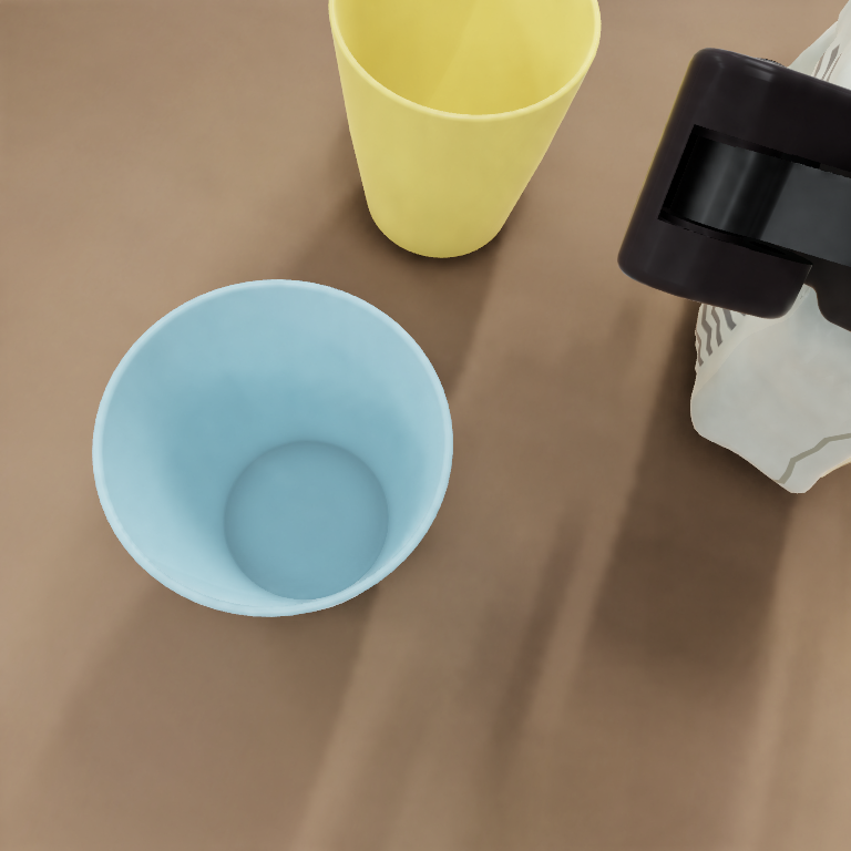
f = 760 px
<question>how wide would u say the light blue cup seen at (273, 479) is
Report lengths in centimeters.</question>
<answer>~7.3 cm.</answer>
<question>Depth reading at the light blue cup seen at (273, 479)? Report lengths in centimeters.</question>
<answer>~23.7 cm.</answer>
